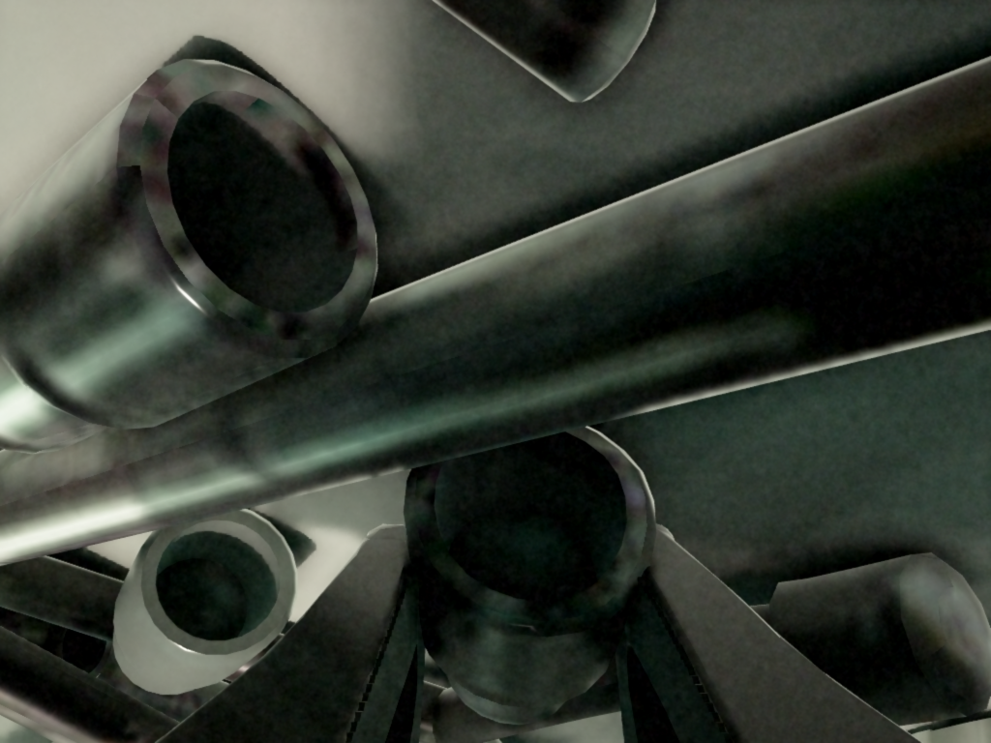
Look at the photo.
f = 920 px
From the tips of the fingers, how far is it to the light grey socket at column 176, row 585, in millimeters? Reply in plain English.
Straight-line range from the fingertips to the light grey socket at column 176, row 585: 62 millimetres.
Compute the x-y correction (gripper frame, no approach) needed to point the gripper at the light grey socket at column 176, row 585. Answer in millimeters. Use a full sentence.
The in-plane displacement from the gripper axis to the light grey socket at column 176, row 585 amounts to 51 millimetres left and 26 millimetres down.
